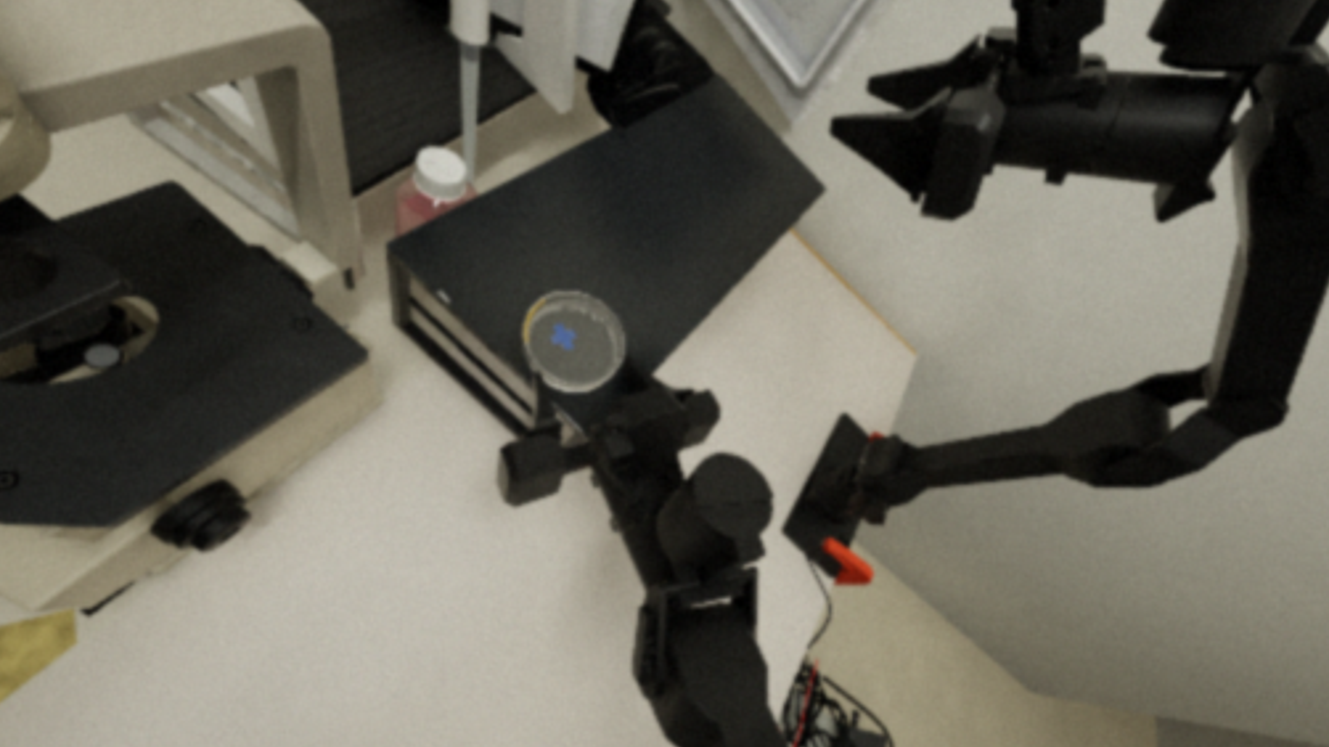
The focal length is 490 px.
The real width of the petri dish lid is roughly 9.2cm.
The straight-line distance between the petri dish lid @ (x=596, y=350) and the pipette stand @ (x=541, y=49) is 33.1cm.
